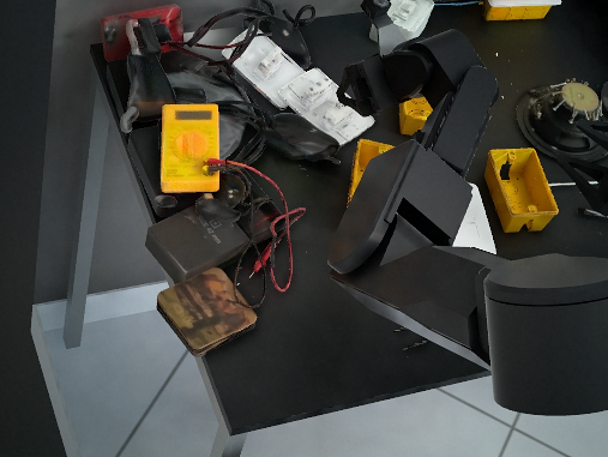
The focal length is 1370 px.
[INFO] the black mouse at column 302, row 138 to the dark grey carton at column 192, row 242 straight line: 0.24 m
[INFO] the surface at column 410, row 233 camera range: 1.44 m
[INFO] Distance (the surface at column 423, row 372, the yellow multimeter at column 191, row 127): 0.41 m
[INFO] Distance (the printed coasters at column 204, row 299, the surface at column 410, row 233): 0.31 m
